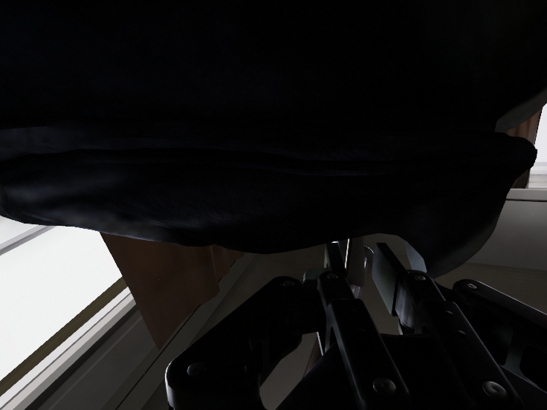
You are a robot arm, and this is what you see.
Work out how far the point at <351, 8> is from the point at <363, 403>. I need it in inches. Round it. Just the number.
4

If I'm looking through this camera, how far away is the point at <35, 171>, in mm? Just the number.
77

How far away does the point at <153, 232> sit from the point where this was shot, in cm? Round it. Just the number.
10

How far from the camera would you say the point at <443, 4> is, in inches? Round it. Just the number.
4

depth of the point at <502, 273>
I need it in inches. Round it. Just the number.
63

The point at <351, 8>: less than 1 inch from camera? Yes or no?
no

